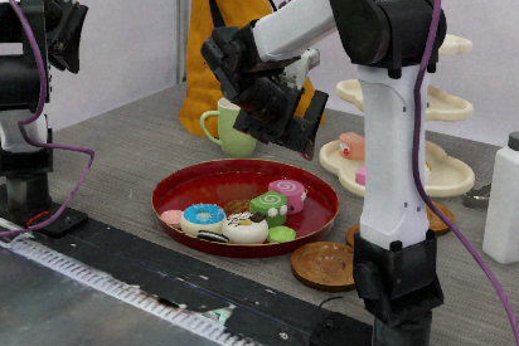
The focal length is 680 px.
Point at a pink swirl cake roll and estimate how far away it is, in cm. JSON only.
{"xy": [296, 196], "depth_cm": 108.6}
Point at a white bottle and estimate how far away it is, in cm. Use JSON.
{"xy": [513, 183], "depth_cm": 93.6}
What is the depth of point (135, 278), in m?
0.91
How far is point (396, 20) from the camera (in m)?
0.66
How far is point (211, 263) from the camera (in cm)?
95.5
